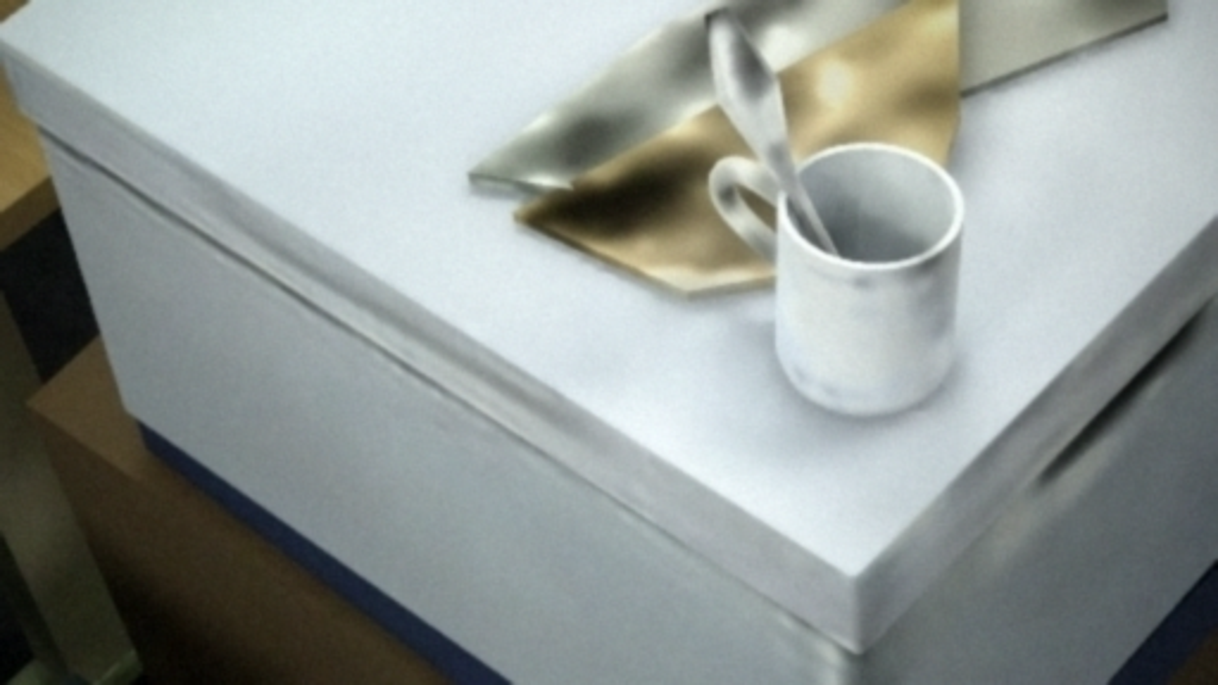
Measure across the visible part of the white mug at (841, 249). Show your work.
Actual size ≈ 10.1 cm
Opposite edges: (830, 147), (860, 416)
Apparent size = √((860 - 830)² + (416 - 147)²) = 271 px
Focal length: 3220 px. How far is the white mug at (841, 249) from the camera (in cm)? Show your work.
Distance from the camera = focal length · actual size / apparent size = 3220 · 10.1 / 271 = 120.0 cm
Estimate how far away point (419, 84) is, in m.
1.364
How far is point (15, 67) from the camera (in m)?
1.422
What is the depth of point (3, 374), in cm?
208.8
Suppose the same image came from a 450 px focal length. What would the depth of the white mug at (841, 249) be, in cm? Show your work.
Distance from the camera = focal length · actual size / apparent size = 450 · 10.1 / 271 = 16.8 cm
